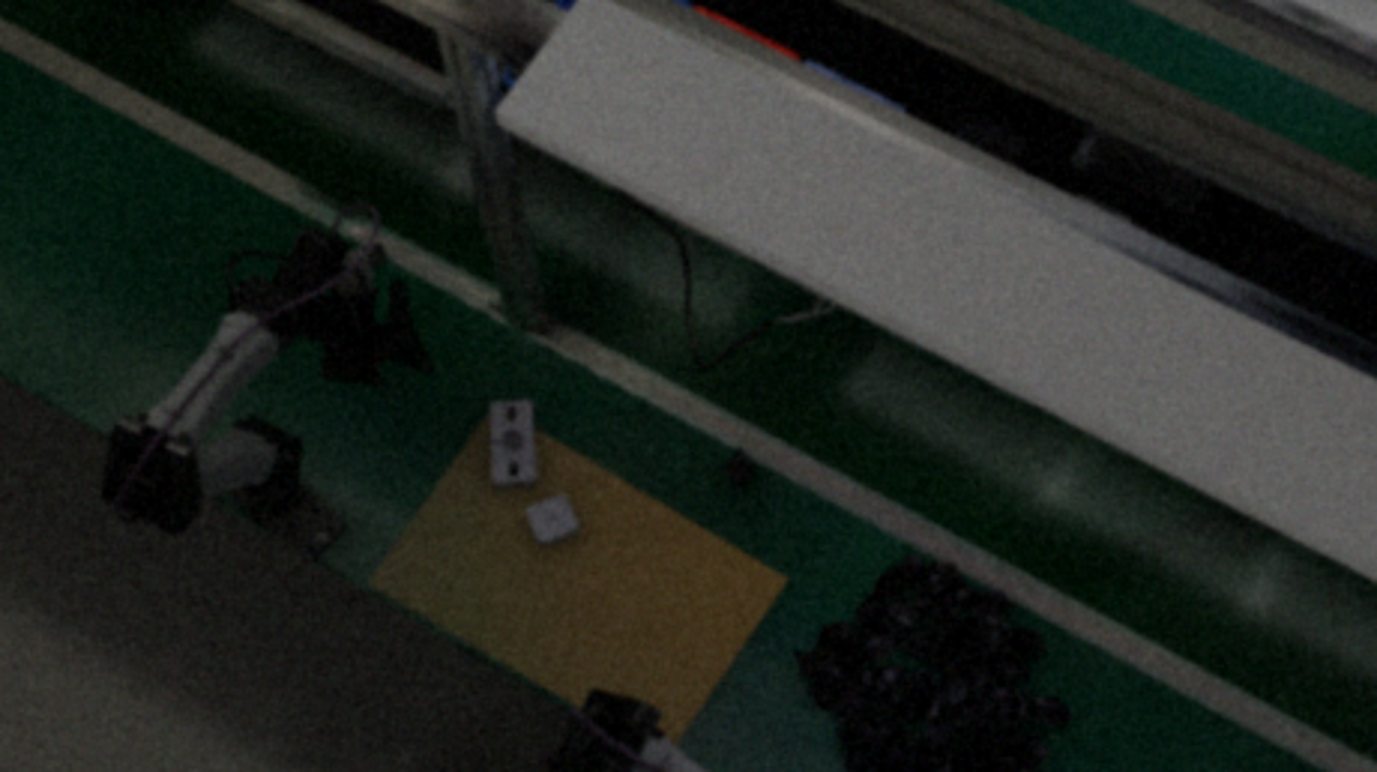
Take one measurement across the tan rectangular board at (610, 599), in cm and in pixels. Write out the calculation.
Real size: about 44.2 cm
Edges: (431, 493), (726, 668)
Apparent size = sqrt((726 - 431)^2 + (668 - 493)^2) = 343 px
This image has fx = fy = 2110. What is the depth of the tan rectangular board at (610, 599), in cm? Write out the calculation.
Depth = focal length * real size / apparent size = 2110 * 44.2 / 343 = 271.9 cm
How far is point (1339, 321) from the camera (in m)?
2.24
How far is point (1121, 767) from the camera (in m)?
2.54
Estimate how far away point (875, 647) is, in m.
2.55
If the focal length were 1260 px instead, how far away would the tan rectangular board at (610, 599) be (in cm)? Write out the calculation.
Depth = focal length * real size / apparent size = 1260 * 44.2 / 343 = 162.4 cm
